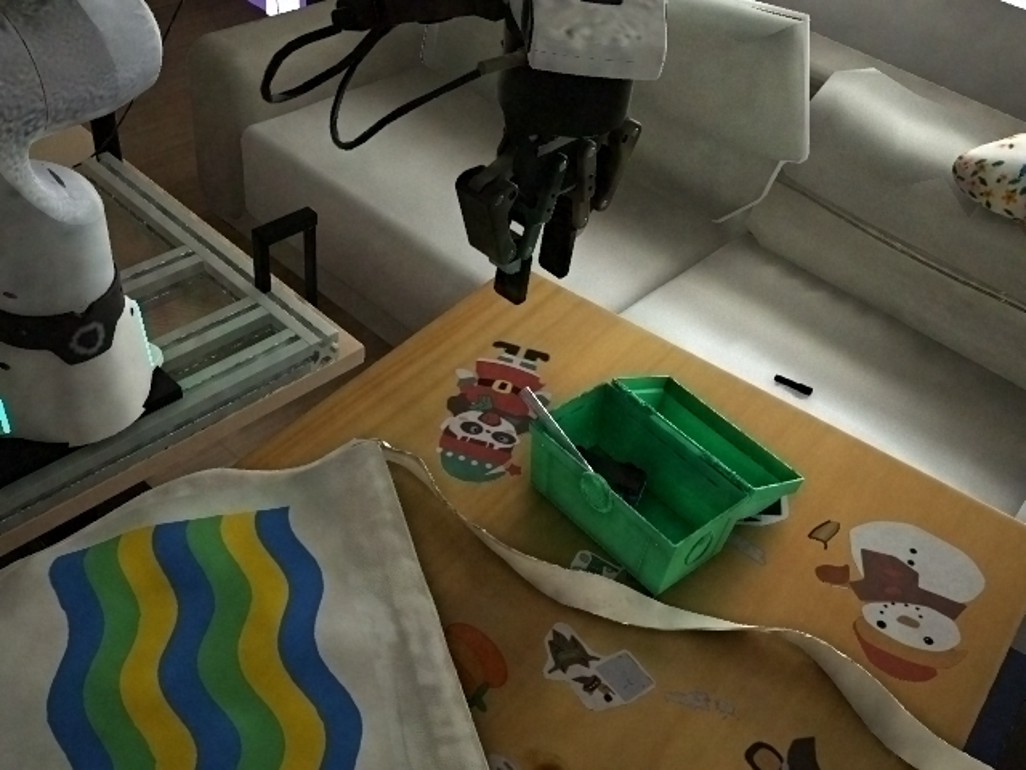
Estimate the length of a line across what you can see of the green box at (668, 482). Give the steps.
Actual size ≈ 14.3 cm
Edge pixels: (575, 397), (727, 535)
Size in pixels = √((727 - 575)² + (535 - 397)²) = 205 px
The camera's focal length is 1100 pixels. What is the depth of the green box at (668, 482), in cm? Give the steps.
Depth = focal length · actual size / size in pixels = 1100 · 14.3 / 205 = 76.7 cm
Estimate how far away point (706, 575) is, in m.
0.751
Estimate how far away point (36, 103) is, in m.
0.806
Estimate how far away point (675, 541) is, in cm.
76.7
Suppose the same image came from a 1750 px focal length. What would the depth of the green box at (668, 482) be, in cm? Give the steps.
Depth = focal length · actual size / size in pixels = 1750 · 14.3 / 205 = 122.1 cm
